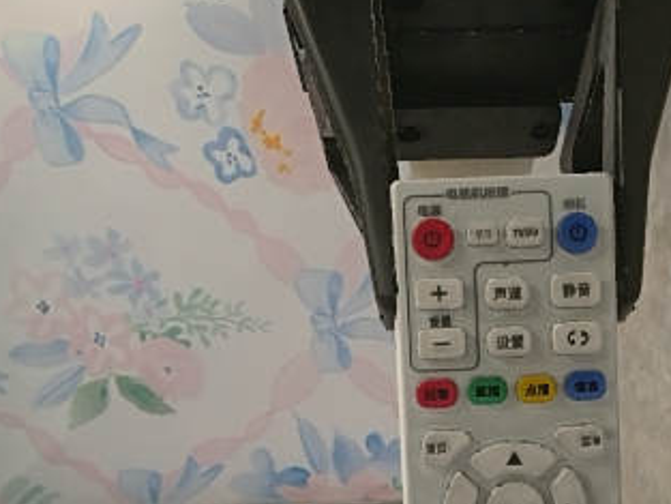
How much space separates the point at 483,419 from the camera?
129 mm

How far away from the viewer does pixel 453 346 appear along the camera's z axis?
0.13 metres

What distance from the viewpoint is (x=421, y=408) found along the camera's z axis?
0.13 meters

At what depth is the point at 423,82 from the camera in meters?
0.19

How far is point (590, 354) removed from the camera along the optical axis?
0.13 metres

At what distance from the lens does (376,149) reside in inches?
5.61

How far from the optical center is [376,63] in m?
0.15
